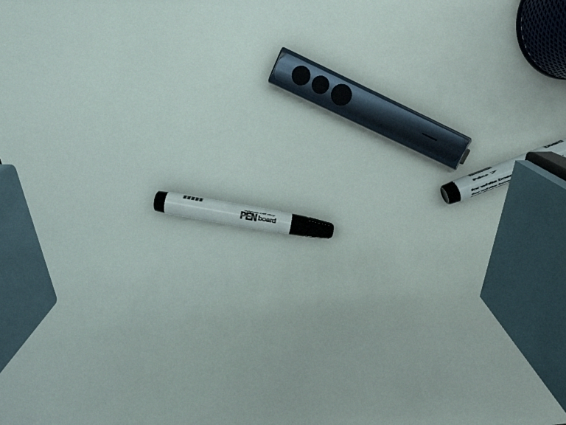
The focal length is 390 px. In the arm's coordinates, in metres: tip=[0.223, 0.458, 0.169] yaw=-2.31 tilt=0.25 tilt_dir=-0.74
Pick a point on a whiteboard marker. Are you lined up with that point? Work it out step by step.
Whiteboard marker: pixel (233, 218)
Where the gripper would land: (276, 160)
Offset right in the picture ≈ -0.032 m
Offset up in the picture ≈ -0.041 m
Picture right, in the arm's axes = (cos(yaw), sin(yaw)) = (cos(-2.31), sin(-2.31)) = (-0.674, -0.739)
Picture up, in the arm's axes = (-sin(yaw), cos(yaw)) = (0.739, -0.674)
Move = offset right × picture right + offset up × picture up = -0.032 × (-0.674, -0.739) + (-0.041) × (0.739, -0.674) = (-0.009, 0.051) m
Goal = tip + move = (0.223, 0.458) + (-0.009, 0.051) = (0.214, 0.509) m
Length of the move = √((-0.009)² + 0.051²) = 0.052 m
Lined up (within 0.02 m)? 0.052 ≥ 0.02, so no
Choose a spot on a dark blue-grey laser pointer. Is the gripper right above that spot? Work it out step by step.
Dark blue-grey laser pointer: pixel (353, 102)
Where the gripper would land: (276, 160)
Offset right in the picture ≈ 0.054 m
Offset up in the picture ≈ 0.040 m
Picture right, in the arm's axes = (cos(yaw), sin(yaw)) = (cos(-2.31), sin(-2.31)) = (-0.674, -0.739)
Picture up, in the arm's axes = (-sin(yaw), cos(yaw)) = (0.739, -0.674)
Move = offset right × picture right + offset up × picture up = 0.054 × (-0.674, -0.739) + 0.040 × (0.739, -0.674) = (-0.007, -0.067) m
Goal = tip + move = (0.223, 0.458) + (-0.007, -0.067) = (0.216, 0.391) m
Length of the move = √((-0.007)² + (-0.067)²) = 0.067 m
Lined up (within 0.02 m)? 0.067 ≥ 0.02, so no
